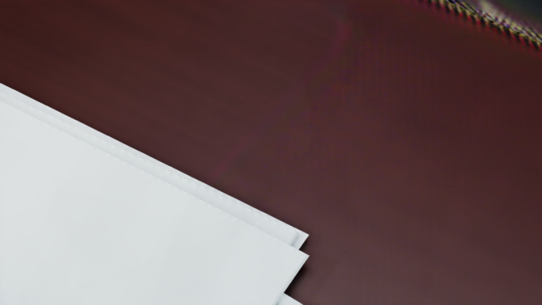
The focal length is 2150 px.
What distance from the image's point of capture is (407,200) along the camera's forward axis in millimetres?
670

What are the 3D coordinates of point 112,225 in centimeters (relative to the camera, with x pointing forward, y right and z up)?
(65.0, -4.8, -2.2)

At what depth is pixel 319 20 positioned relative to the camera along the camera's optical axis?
714 mm

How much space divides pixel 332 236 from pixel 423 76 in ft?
0.24

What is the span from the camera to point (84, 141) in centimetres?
67.2

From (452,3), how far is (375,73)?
42 millimetres

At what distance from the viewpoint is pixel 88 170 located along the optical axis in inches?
26.08

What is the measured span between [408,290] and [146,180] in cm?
8.7

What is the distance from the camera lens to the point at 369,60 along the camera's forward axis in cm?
70.5

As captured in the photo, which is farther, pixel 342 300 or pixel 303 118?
pixel 303 118

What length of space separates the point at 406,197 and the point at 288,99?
0.05 m

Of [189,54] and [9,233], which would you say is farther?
[189,54]

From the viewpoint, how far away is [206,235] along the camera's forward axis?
650 millimetres

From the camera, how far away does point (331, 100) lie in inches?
27.30

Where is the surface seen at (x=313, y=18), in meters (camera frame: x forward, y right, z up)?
(0.714, 0.014, 0.045)

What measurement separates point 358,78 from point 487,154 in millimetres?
50

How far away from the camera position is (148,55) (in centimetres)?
70.1

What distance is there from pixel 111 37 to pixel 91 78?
0.02m

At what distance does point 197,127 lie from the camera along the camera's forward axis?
0.68m

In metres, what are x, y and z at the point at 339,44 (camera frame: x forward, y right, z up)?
(0.708, 0.022, 0.036)
